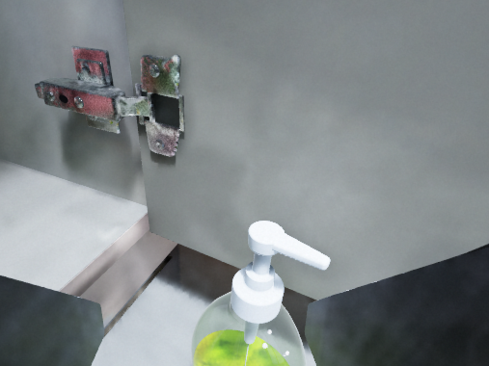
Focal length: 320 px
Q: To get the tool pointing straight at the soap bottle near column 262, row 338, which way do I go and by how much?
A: Right: 1.2 inches and down: 2.6 inches.
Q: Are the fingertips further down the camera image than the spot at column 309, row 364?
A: No.
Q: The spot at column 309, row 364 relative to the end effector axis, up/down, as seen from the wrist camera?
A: Down: 6.3 inches.
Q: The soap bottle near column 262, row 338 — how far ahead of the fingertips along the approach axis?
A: 2.5 inches.
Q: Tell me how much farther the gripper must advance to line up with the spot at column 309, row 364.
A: 5.3 inches.
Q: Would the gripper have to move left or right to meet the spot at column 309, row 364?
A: Right.
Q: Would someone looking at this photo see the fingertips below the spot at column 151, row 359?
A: No.
